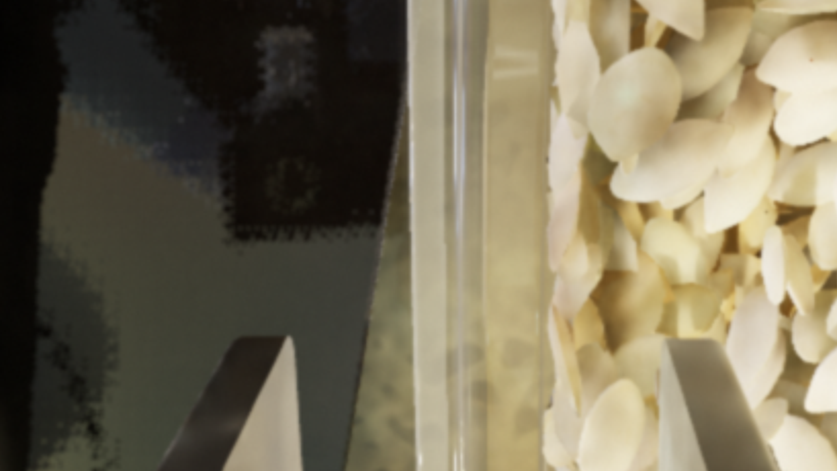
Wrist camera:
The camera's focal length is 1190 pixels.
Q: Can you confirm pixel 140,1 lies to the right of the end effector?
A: No
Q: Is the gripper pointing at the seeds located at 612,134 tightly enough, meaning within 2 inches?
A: Yes
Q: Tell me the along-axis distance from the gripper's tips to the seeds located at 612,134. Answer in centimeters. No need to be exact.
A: About 3 centimeters, forward only.
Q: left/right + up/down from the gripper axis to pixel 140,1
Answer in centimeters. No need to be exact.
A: Shift 6 centimeters left and 4 centimeters up.
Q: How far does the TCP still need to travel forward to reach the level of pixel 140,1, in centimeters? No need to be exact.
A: 8 centimeters in the pointing direction.
